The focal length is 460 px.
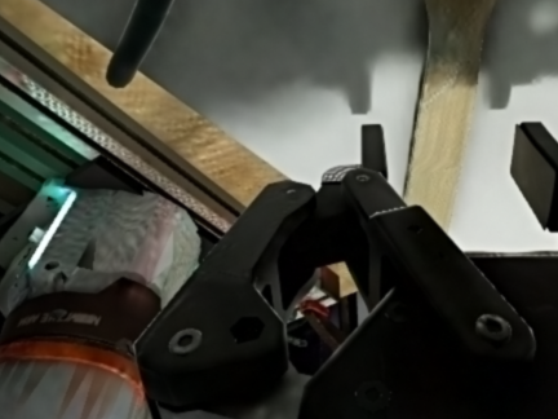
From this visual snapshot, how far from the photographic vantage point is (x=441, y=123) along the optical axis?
174 mm

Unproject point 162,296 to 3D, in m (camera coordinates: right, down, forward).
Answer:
(-0.096, 0.071, 0.445)

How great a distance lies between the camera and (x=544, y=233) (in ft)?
0.77

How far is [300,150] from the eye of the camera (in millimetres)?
205

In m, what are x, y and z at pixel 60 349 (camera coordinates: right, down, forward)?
(-0.147, 0.093, 0.372)

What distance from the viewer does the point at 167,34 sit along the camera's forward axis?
168 millimetres

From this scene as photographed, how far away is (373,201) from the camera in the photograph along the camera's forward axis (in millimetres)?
108

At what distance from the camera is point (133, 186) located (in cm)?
45.6

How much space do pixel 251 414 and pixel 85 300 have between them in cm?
34.9

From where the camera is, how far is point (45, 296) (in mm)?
402

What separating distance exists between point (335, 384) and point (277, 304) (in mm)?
36

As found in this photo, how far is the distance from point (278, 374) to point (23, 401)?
33.0 cm

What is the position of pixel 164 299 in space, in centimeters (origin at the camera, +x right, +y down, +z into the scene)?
(-9.5, 7.4, 44.9)

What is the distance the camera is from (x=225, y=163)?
48.9 cm

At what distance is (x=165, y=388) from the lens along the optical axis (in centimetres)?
7.9
